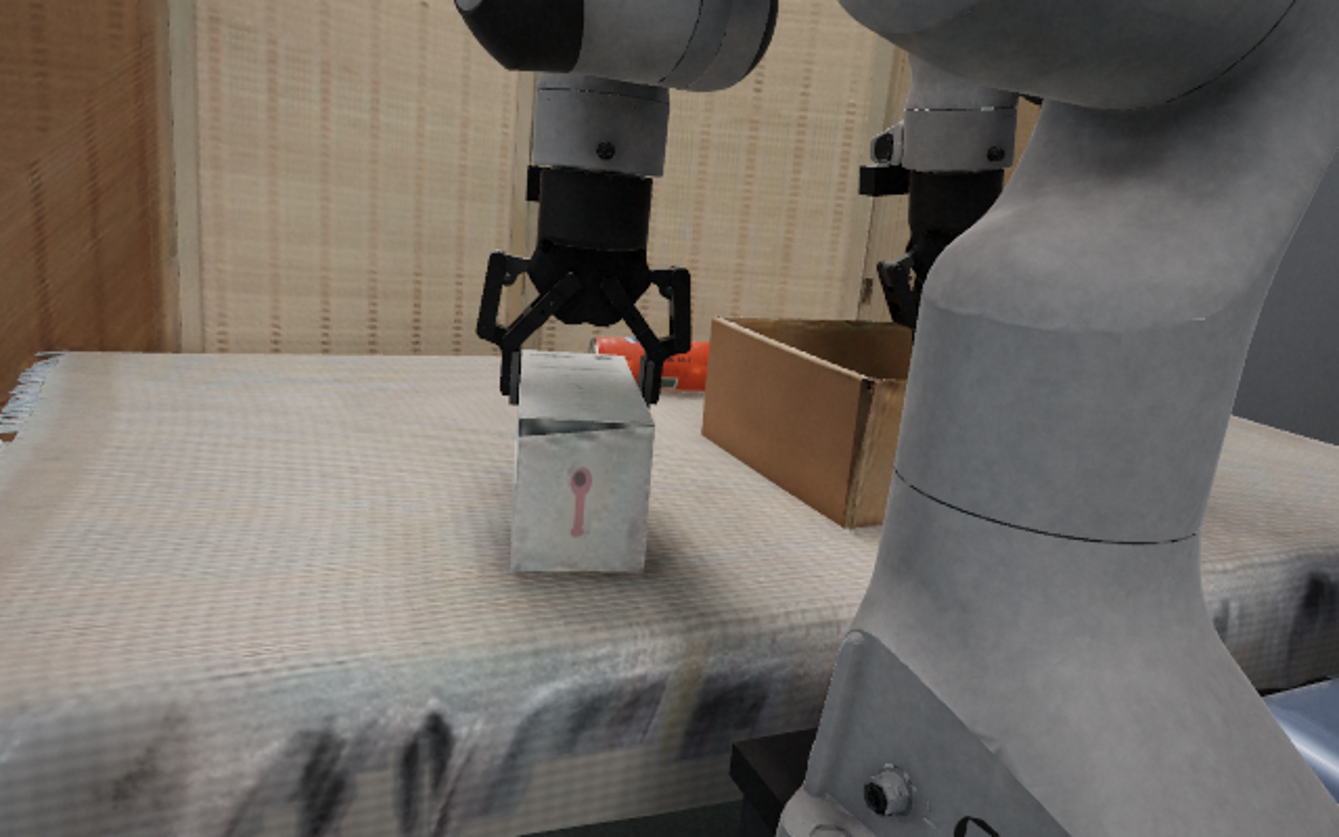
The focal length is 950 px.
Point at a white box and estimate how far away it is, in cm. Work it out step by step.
Location: (580, 505)
Endpoints: (514, 459), (652, 467)
Span in pixels = sqrt((652 - 514)^2 + (467 - 459)^2) = 138 px
Physical span: about 8.5 cm
Distance from the camera = focal length * physical span / span in pixels = 950 * 8.5 / 138 = 58.5 cm
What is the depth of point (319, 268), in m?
1.19
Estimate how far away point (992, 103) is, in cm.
73.4
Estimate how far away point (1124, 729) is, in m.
0.29
